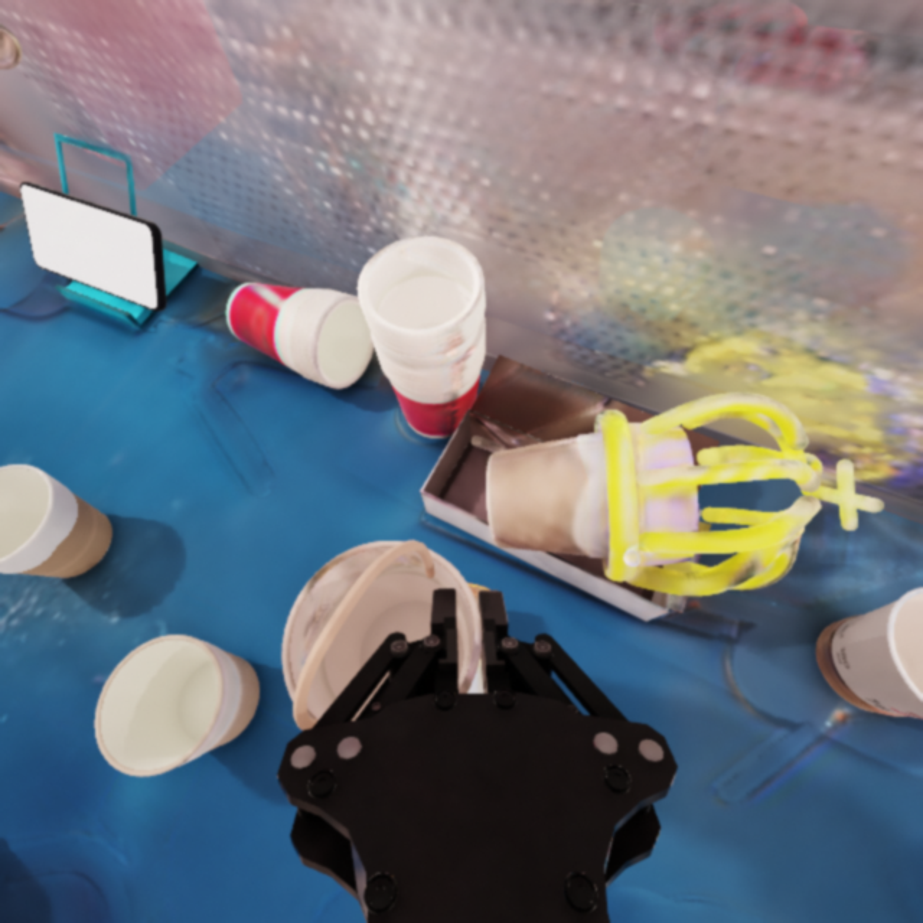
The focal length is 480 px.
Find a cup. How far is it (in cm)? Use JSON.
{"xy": [599, 508], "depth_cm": 24.3}
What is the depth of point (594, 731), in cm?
11.7
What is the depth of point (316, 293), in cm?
36.5
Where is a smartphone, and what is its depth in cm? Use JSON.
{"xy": [85, 253], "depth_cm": 43.1}
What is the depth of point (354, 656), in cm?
21.2
